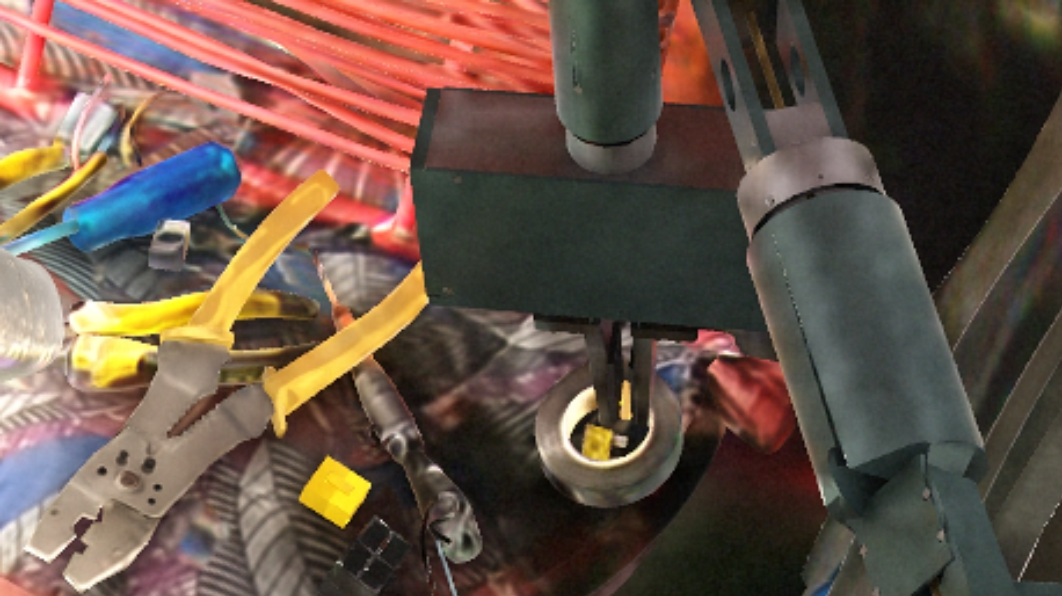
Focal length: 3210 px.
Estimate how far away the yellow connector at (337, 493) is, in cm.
136.7
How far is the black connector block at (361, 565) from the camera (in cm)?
131.8
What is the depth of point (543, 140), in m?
1.23
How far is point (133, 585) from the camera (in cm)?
131.8
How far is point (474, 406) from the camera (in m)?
1.40
